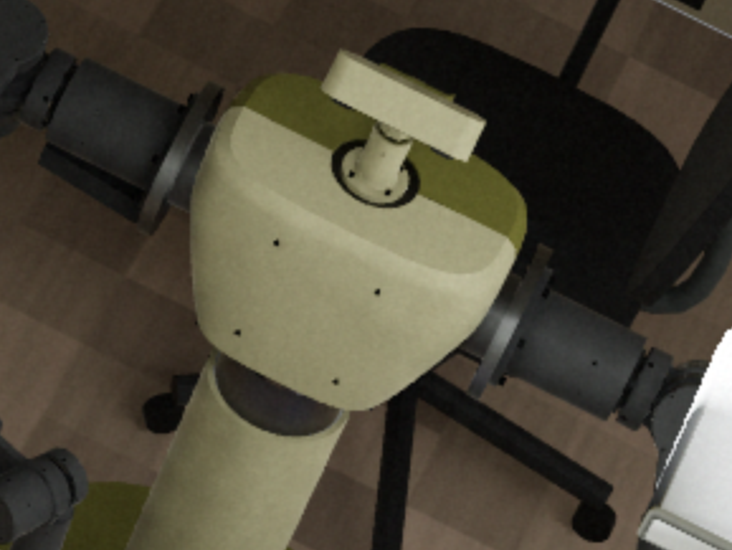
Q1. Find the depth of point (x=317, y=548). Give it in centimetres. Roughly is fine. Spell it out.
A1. Five hundred seventy-nine centimetres.

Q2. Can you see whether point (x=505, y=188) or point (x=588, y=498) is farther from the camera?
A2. Point (x=588, y=498).

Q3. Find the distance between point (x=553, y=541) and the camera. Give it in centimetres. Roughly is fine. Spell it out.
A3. Five hundred ninety-two centimetres.

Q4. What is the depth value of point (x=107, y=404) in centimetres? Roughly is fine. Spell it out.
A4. Five hundred eighty-four centimetres.

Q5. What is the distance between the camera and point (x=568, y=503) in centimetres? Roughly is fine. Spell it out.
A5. Five hundred ninety-seven centimetres.

